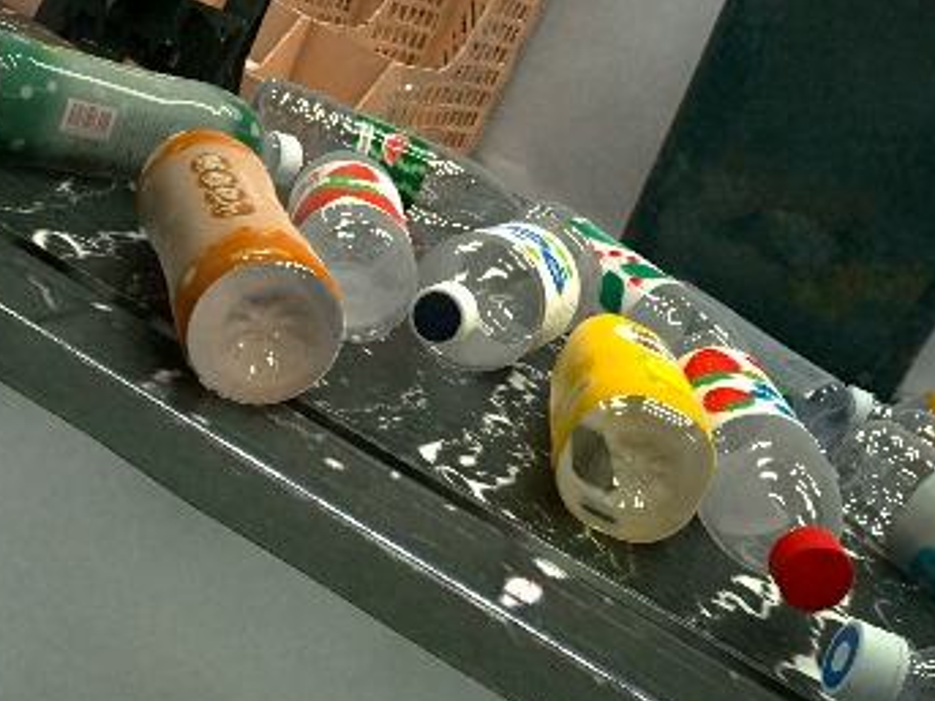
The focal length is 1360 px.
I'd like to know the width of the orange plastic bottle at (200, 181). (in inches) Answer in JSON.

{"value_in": 2.4}

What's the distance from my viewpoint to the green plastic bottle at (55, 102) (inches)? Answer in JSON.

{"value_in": 27.0}

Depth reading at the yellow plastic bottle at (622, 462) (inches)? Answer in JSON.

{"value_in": 23.0}

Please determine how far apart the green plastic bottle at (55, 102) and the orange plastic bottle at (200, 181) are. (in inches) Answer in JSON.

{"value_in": 4.8}

